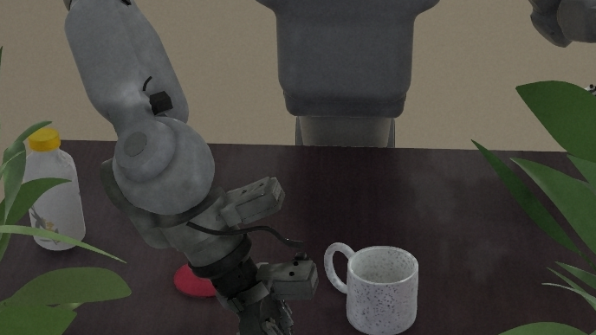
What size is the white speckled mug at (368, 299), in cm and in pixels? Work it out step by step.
Real span ≈ 11.5 cm
Edges: (367, 333), (372, 246)
Span in the image = √((372 - 367)² + (333 - 246)²) = 87 px
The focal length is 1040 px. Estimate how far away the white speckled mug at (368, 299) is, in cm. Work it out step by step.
Depth = focal length · real span / span in the image = 1040 · 11.5 / 87 = 137.5 cm
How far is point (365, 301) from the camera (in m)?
1.310
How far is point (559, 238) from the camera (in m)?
1.104
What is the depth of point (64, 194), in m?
1.408
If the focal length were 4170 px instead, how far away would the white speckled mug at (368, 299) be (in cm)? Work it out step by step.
Depth = focal length · real span / span in the image = 4170 · 11.5 / 87 = 551.2 cm
